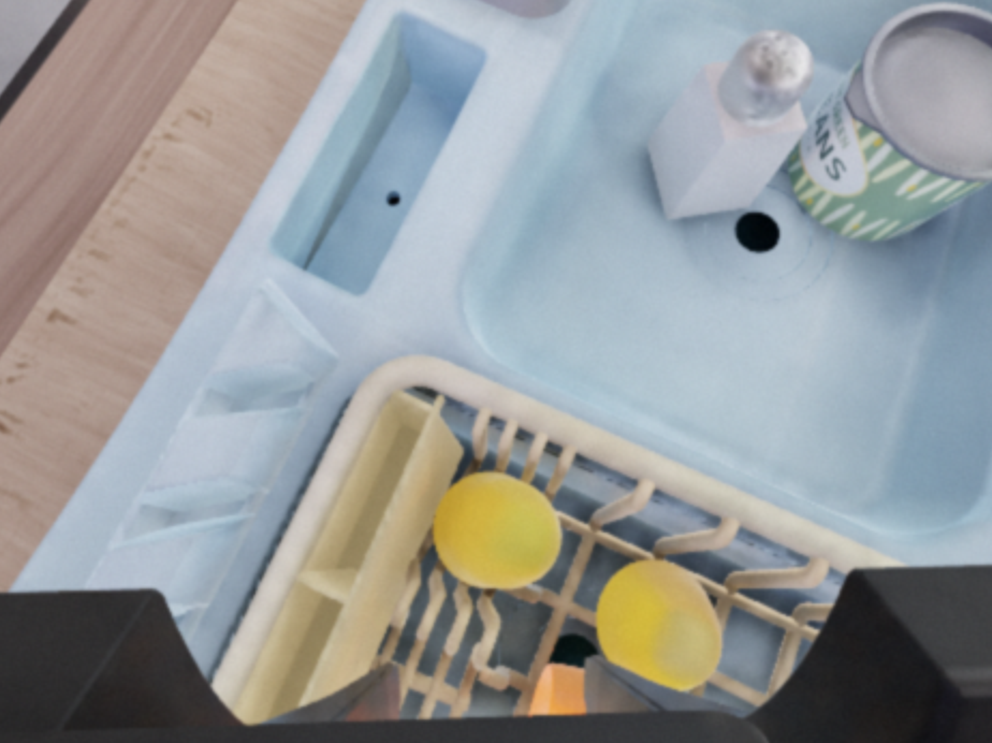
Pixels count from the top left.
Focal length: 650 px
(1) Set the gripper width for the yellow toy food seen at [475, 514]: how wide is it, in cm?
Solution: roughly 3.3 cm
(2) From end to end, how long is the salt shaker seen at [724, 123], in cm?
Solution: roughly 7.9 cm
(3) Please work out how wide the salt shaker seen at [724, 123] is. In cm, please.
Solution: roughly 4.3 cm
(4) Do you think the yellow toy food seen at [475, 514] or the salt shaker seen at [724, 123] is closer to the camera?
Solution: the yellow toy food
